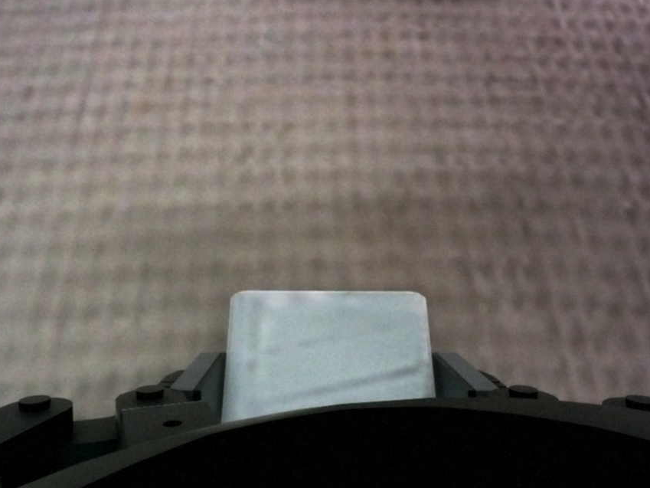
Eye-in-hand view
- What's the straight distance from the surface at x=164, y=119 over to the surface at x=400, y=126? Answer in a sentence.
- The 3D distance between the surface at x=164, y=119 and the surface at x=400, y=126 comes to 90 mm.
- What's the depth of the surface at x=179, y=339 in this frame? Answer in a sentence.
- Relative to the camera, the surface at x=179, y=339 sits at a depth of 172 mm.
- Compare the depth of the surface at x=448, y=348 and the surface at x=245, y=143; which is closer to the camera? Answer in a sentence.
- The surface at x=448, y=348 and the surface at x=245, y=143 differ in depth, and the closer of them is the surface at x=448, y=348.
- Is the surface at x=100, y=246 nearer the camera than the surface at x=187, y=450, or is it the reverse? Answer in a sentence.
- Measured from the camera, the closer of the surface at x=100, y=246 and the surface at x=187, y=450 is the surface at x=187, y=450.
